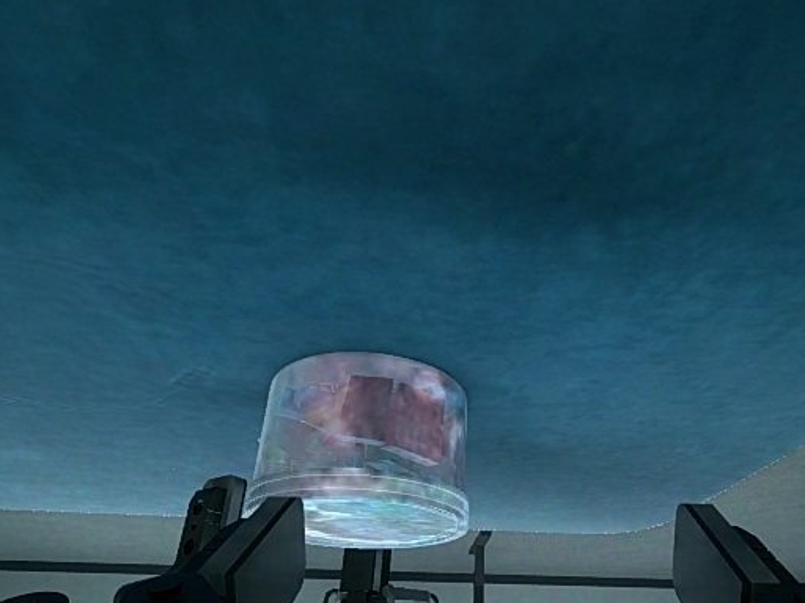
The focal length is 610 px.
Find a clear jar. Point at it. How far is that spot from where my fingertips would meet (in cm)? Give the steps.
Where the fingertips would meet: at (489, 527), depth ≈ 14.7 cm
Clear jar: at (343, 407), depth ≈ 25.6 cm
Ahead = object depth - fingertip depth = 25.6 - 14.7 = 10.9 cm
Right of the fingertips ≈ -6.2 cm
Down from the fingertips ≈ -2.0 cm
Distance = √(ahead² + right² + down²) = √(10.9² + (-6.2)² + (-2.0)²) = 12.7 cm
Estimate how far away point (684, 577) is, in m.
0.133
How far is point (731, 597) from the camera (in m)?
0.107
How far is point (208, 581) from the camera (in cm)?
10.3
